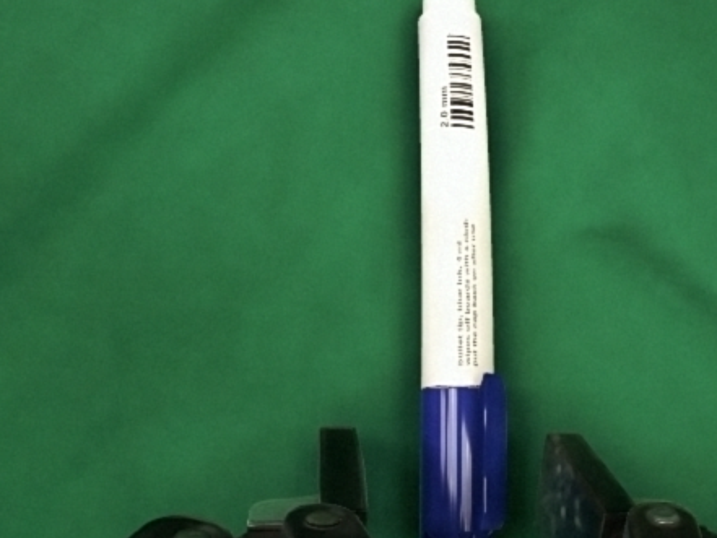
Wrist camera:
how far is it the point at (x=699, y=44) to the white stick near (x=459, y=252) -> roughly 3.6 inches
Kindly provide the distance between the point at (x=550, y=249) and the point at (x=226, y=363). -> 3.1 inches
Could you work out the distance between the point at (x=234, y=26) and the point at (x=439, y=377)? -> About 3.8 inches apart.
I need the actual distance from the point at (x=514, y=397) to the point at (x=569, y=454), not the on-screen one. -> That's roughly 1.3 inches.
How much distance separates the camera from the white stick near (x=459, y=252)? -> Maybe 7.0 inches.
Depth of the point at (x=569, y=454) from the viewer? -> Roughly 6.0 inches from the viewpoint.
